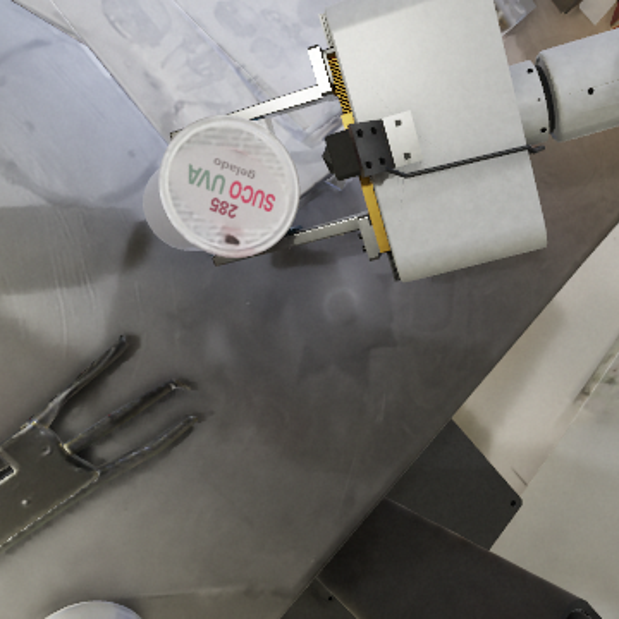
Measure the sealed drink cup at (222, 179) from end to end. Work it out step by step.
True size ≈ 7.4 cm
Endpoints: (215, 254), (229, 115)
Size in the image = sqrt((229 - 215)^2 + (254 - 115)^2) = 140 px
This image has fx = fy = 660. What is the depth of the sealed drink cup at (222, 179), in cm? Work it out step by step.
Distance from the camera = focal length * true size / size in the image = 660 * 7.4 / 140 = 34.9 cm
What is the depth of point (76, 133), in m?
0.452
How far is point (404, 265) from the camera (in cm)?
37.7
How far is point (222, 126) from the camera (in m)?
0.346
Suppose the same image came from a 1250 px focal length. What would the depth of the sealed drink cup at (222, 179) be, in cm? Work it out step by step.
Distance from the camera = focal length * true size / size in the image = 1250 * 7.4 / 140 = 66.1 cm
